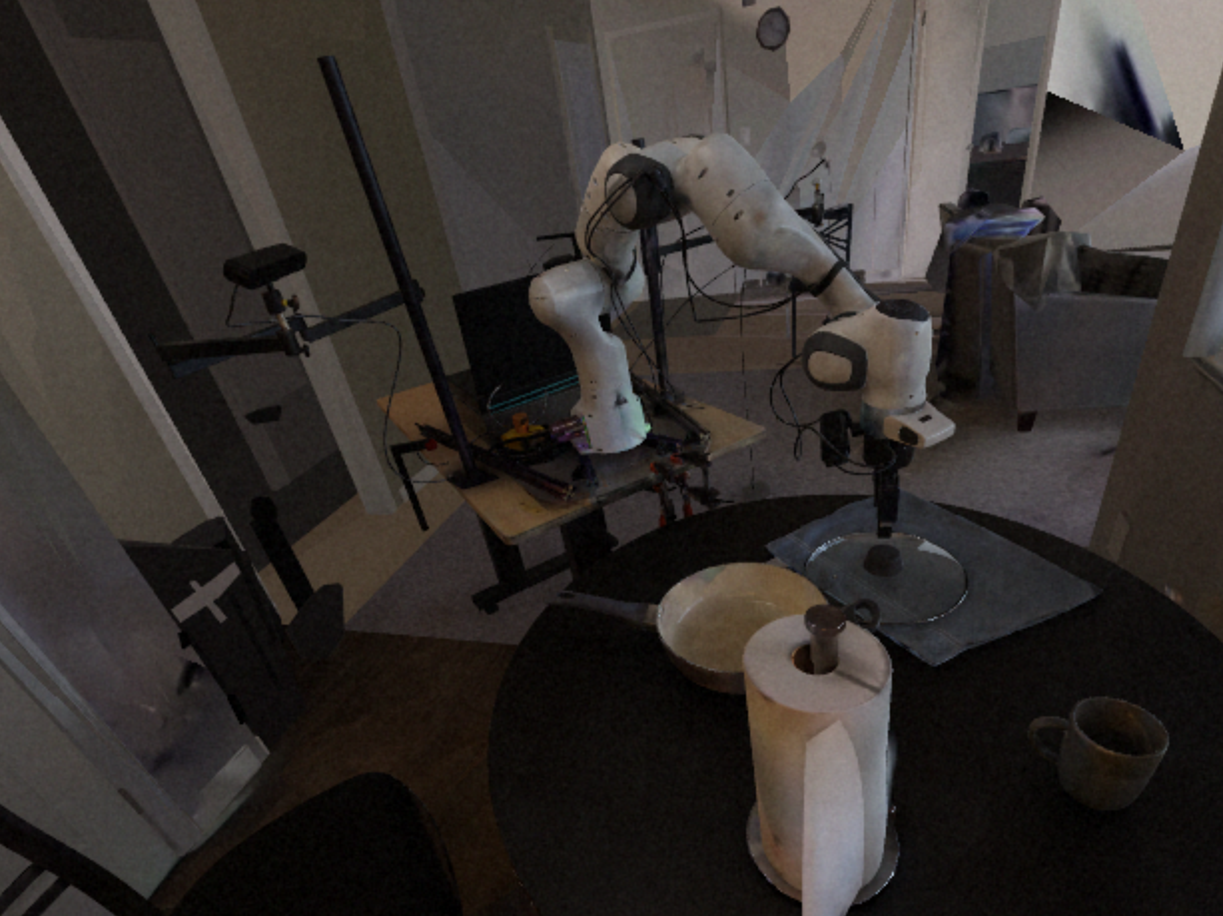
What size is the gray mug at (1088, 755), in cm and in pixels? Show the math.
True span ≈ 11.9 cm
Opposite edges: (1061, 783), (1138, 706)
Span in pixels = √((1138 - 1061)² + (783 - 706)²) = 109 px
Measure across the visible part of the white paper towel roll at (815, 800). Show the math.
True span ≈ 12.6 cm
Opposite edges: (758, 807), (885, 793)
Span in pixels = √((885 - 758)² + (807 - 793)²) = 128 px
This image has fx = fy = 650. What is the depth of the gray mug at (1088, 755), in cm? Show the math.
Depth = focal length × true span / span in pixels = 650 × 11.9 / 109 = 71.0 cm
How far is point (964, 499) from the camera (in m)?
2.668
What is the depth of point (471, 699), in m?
2.087
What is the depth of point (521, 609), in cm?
245.3
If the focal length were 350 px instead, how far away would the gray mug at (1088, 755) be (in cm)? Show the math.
Depth = focal length × true span / span in pixels = 350 × 11.9 / 109 = 38.2 cm
